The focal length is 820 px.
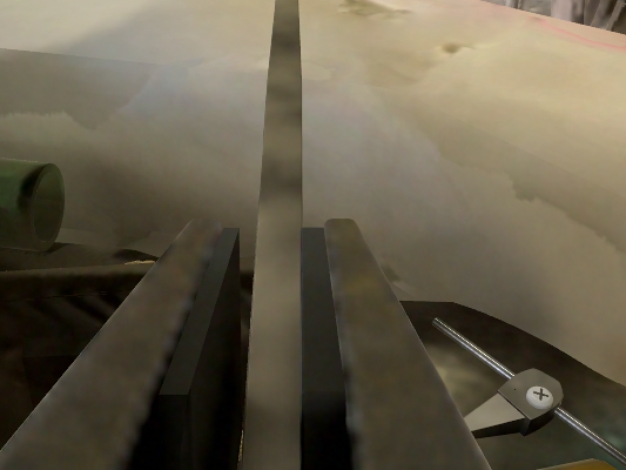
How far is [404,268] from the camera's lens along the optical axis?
0.342 meters

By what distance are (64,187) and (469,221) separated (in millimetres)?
167

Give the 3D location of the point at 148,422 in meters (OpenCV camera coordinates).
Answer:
(-0.011, 0.012, 0.054)

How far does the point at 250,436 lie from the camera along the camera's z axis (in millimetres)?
107

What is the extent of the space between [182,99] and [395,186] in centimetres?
9.1

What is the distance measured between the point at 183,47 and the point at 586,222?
6.76 inches

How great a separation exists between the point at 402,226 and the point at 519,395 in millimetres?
90

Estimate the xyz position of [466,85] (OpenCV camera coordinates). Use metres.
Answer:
(0.060, -0.058, 0.321)

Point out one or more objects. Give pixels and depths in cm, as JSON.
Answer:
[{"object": "dark green cylinder", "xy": [20, 217], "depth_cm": 31.1}, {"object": "small grey fitting", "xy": [534, 410], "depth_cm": 26.8}]

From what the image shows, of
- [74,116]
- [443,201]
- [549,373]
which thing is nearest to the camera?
[549,373]

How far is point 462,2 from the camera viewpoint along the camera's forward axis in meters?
0.380

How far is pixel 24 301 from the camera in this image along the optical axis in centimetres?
25.0

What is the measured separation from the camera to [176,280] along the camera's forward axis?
78 millimetres

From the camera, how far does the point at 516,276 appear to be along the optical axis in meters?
0.304

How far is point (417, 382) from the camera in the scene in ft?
0.182

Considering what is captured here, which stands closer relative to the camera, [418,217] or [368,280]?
[368,280]

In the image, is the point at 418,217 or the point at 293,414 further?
the point at 418,217

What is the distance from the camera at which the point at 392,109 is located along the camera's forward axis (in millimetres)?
316
